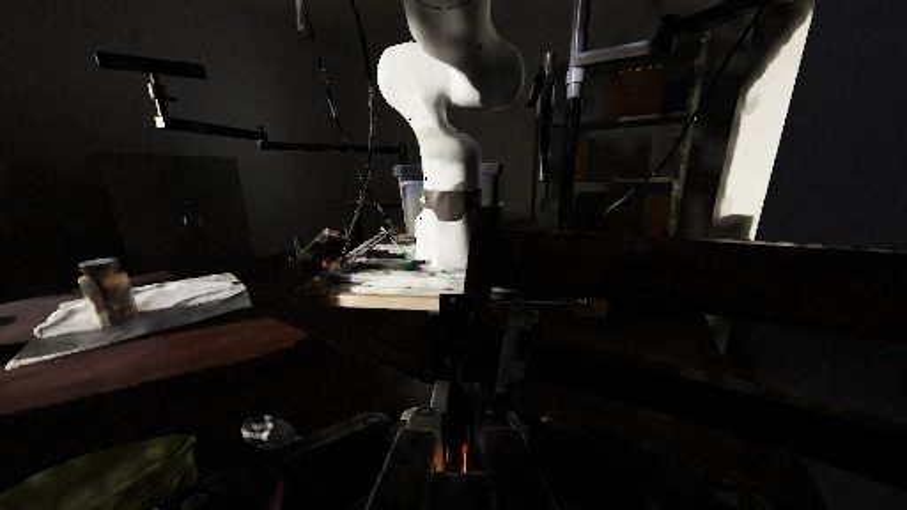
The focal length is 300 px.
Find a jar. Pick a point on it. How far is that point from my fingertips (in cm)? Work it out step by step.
Where the fingertips would meet: at (456, 401), depth ≈ 15.1 cm
Jar: at (107, 300), depth ≈ 47.5 cm
Forward = object depth - fingertip depth = 47.5 - 15.1 = 32.4 cm
Right of the fingertips ≈ -55.6 cm
Down from the fingertips ≈ -0.2 cm
Distance = √(forward² + right² + down²) = √(32.4² + (-55.6)² + (-0.2)²) = 64.4 cm
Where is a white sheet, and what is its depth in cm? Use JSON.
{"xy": [68, 321], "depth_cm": 50.2}
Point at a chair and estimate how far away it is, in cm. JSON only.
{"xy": [838, 275], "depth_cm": 22.7}
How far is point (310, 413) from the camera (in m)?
0.303
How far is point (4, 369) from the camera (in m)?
0.384
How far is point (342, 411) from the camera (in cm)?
30.5
